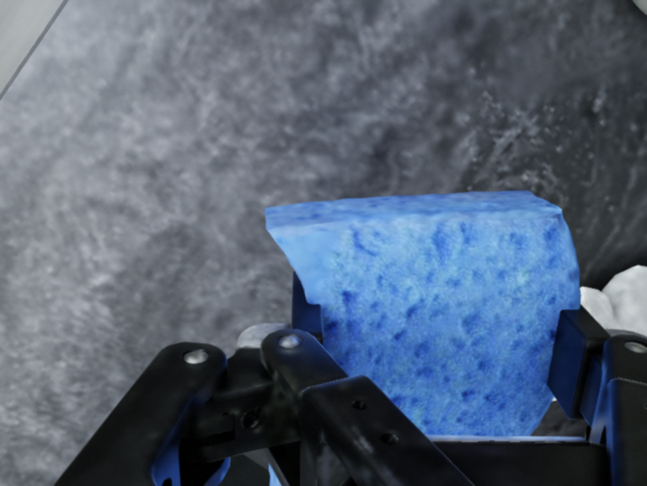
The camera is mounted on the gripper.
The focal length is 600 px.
How far is the point at <233, 102> from where the picture was taken?
[A] 25.1 cm
[B] 51.6 cm
[A]
How far is the point at <557, 24> from where the picture was taken?
[A] 6.2 cm
[B] 12.4 cm
[C] 48.4 cm
[D] 24.5 cm
[D]
How far is the point at <318, 256> from where the picture was taken?
[A] 7.4 cm
[B] 14.1 cm
[C] 51.6 cm
[D] 27.0 cm
[B]
How far is the point at <532, 292> from where the picture was taken?
[A] 14.5 cm
[B] 29.8 cm
[A]
How far is the point at <297, 91> from where the picture was taken?
[A] 50.0 cm
[B] 25.0 cm
[B]
